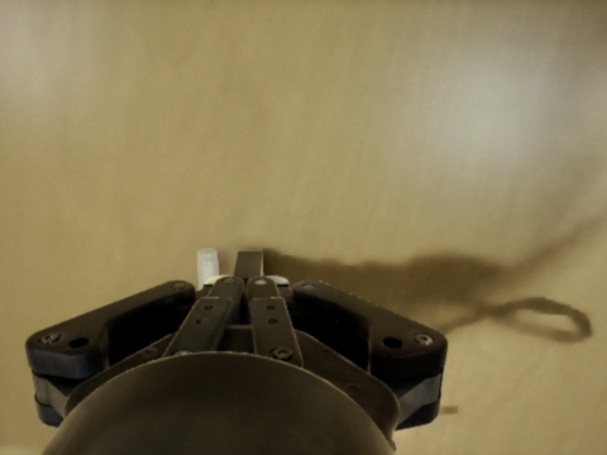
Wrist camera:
Question: From the camera, how far is point (41,70)? No need to be exact.
Answer: Looks like 18 cm.

Question: Along the viewing direction, how far away is point (497,168)? No need to be exact.
Answer: That's 21 cm.

Question: Point (6,258) — depth? No need to be exact.
Answer: 21 cm or so.

Question: Point (421,75) is how far from the camera? No need to be exact.
Answer: About 20 cm from the camera.

Question: How far away does point (368,60) sit from the point where this was shot? No need to be exact.
Answer: Approximately 19 cm.

Question: Judge whether point (262,420) lies more than 8 cm away from the camera. Return a boolean.
Answer: False

Question: distance point (497,168) and point (41,70)
No need to be exact.
Answer: It comes to 22 cm.

